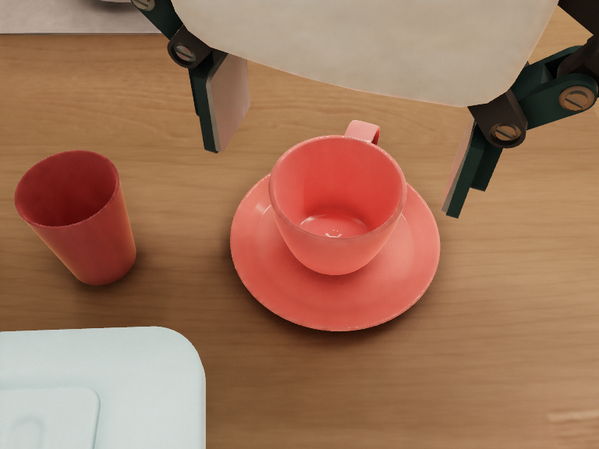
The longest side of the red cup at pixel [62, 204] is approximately 61 mm.
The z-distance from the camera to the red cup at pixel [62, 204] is 258 mm.
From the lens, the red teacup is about 273 mm away.
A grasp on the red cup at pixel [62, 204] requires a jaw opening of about 40 mm.
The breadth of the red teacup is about 59 mm.
